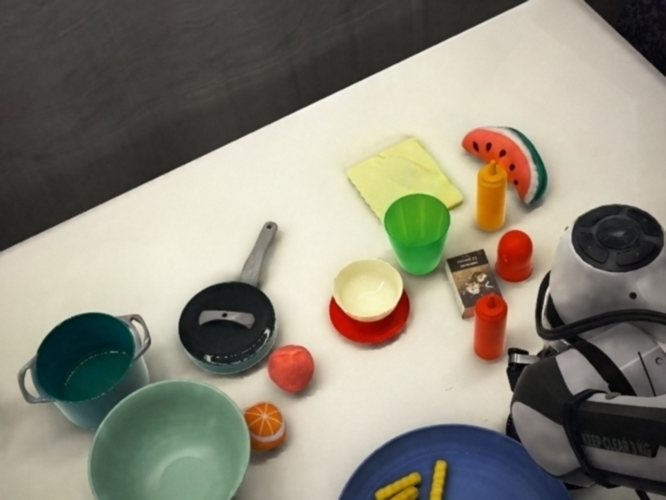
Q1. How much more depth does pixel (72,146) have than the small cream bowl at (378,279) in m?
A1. Around 0.33 m.

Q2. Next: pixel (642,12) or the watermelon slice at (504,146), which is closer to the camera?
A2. The watermelon slice at (504,146).

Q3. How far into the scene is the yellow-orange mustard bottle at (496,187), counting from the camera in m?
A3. Around 1.15 m.

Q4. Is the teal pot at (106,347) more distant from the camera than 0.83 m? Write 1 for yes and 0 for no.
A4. 1

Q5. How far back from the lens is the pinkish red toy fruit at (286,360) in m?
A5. Around 1.08 m.

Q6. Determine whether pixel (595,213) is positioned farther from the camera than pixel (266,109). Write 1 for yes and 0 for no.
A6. 0

